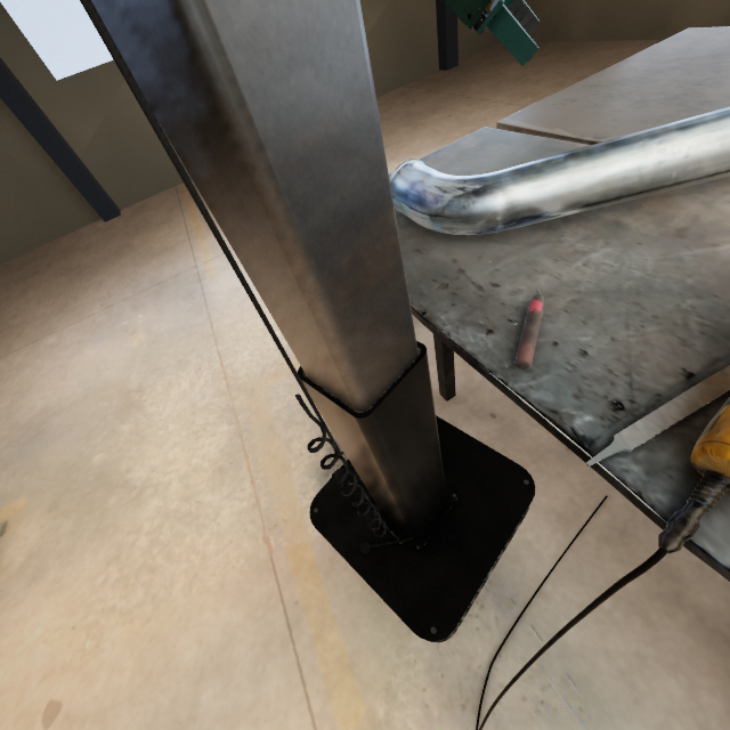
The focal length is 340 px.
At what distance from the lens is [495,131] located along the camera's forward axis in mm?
935

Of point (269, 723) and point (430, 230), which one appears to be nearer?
point (430, 230)

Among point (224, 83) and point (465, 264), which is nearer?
point (224, 83)

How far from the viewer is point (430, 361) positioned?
1677mm

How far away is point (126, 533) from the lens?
4.837ft

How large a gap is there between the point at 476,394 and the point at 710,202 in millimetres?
1027

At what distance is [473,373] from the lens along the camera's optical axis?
157.4cm

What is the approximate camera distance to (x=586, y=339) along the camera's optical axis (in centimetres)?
44.6

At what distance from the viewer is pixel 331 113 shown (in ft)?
0.750

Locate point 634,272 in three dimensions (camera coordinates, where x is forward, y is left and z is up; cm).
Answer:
(49.9, -39.3, 13.5)

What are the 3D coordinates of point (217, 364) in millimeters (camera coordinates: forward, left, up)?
(2041, 880, 3)

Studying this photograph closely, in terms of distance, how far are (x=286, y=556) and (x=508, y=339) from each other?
3.892ft

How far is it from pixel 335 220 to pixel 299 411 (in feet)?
4.832

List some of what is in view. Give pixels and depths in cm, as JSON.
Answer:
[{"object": "yellow angle grinder", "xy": [713, 473], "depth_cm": 30.0}, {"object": "flat steel file", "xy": [667, 418], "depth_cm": 35.5}, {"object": "black grinder power cord", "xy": [658, 557], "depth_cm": 28.8}, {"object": "long curved silver pipe", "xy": [657, 171], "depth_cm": 51.9}]

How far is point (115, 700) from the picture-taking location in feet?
3.609

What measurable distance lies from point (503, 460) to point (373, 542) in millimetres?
412

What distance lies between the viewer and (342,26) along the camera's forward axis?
211mm
